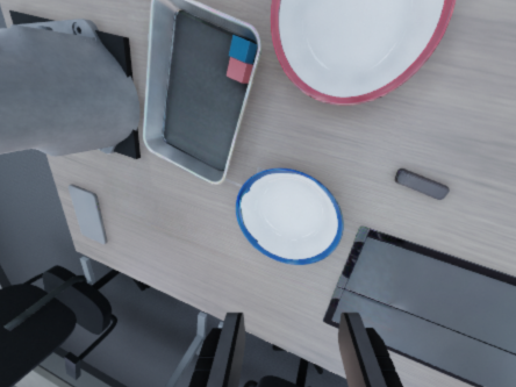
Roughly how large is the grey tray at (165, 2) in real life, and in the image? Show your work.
True size ≈ 19.6 cm
Edge pixels: (167, 161), (211, 8)
Apparent size = sqrt((211 - 167)^2 + (161 - 8)^2) = 159 px
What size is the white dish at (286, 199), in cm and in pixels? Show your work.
True size ≈ 14.3 cm
Edge pixels: (236, 216), (342, 216)
Apparent size = 342 - 236 = 106 px
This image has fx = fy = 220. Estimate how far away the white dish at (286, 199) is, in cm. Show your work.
Depth = focal length * true size / apparent size = 220 * 14.3 / 106 = 29.7 cm
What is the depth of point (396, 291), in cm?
30.8
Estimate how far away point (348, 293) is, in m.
0.336
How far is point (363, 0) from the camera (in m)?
0.197
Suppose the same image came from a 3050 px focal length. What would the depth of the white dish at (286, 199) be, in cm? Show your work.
Depth = focal length * true size / apparent size = 3050 * 14.3 / 106 = 411.5 cm
